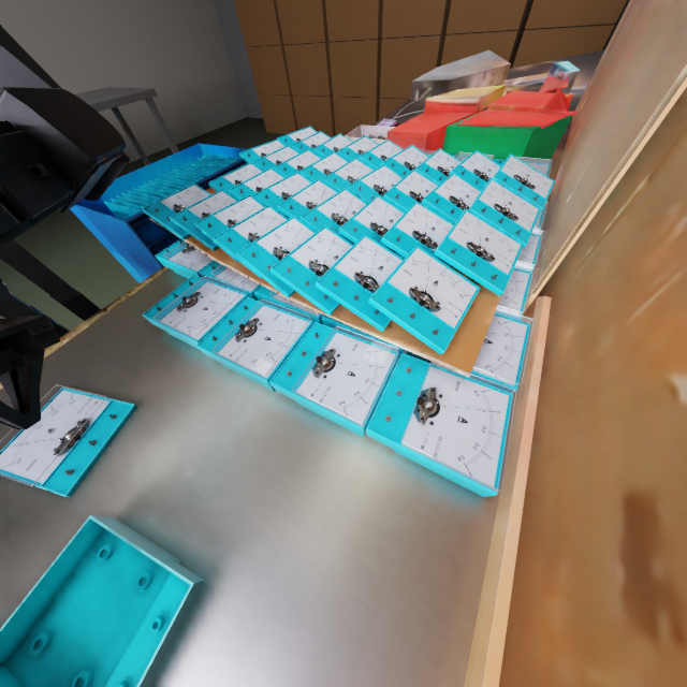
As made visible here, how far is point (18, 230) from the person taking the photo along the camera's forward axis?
0.241 m

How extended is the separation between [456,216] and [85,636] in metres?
0.583

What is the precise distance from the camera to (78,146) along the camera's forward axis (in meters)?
0.298

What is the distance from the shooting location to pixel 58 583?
19.6 centimetres

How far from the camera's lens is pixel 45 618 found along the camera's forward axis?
0.620 ft

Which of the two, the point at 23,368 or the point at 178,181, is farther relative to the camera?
the point at 178,181

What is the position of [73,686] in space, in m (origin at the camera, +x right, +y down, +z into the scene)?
(-0.181, 0.230, 0.166)

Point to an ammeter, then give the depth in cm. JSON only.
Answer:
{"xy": [430, 424], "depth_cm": 22.0}

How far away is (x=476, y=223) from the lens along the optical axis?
13.59 inches

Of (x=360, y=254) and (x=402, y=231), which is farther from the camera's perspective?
(x=402, y=231)

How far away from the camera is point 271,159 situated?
1.807 ft

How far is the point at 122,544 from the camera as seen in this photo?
0.213m

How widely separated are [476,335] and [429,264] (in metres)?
0.101

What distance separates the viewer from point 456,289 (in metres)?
0.294

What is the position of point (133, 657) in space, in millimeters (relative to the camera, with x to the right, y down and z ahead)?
(-143, 214, 169)

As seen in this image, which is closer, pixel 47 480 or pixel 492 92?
pixel 47 480

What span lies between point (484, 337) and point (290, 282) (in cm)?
22.9

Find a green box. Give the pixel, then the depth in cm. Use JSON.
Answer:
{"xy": [496, 140], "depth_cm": 55.2}

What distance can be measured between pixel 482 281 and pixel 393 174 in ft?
1.003
